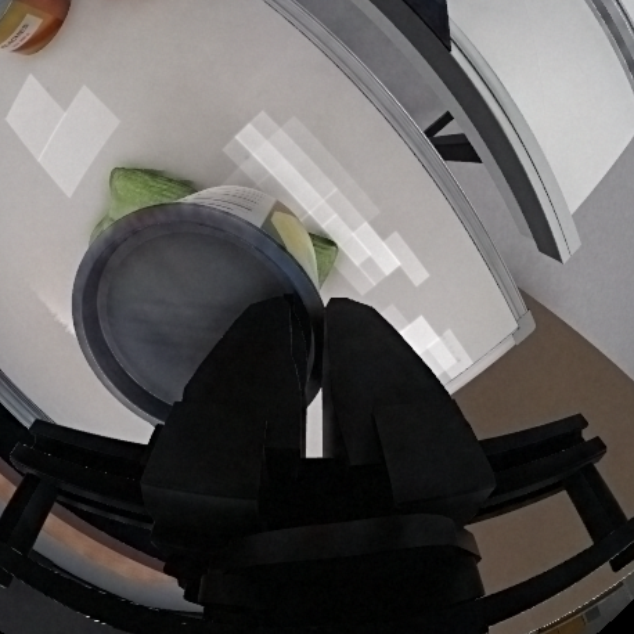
1. What's the range from the camera to the spot at (187, 96)? No need to be exact. Say it as you would aloud.
five inches
2. Is the separation between the spot at (303, 172) and the camera under 4 inches? True or false?
false
3. Which of the spot at (331, 251) and the spot at (267, 251) is at the front, depth-wise?
the spot at (267, 251)
